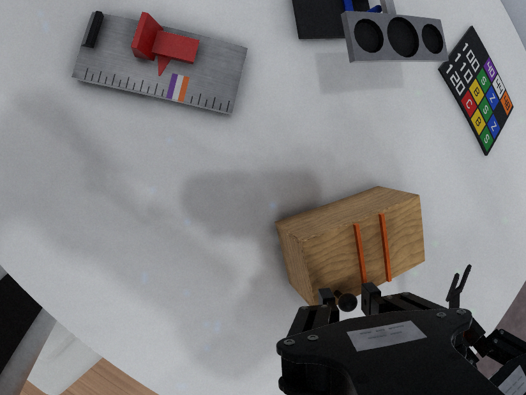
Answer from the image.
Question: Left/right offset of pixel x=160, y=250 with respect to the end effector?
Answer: Left by 12.6 centimetres.

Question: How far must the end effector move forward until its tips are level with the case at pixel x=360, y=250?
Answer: 1.7 centimetres.

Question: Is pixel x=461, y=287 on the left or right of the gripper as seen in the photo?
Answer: Right.

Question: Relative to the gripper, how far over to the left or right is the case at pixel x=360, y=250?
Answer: Right by 1.4 centimetres.

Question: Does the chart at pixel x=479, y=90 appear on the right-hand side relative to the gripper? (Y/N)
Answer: Y.

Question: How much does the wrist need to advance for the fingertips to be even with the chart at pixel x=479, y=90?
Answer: 11.1 centimetres.

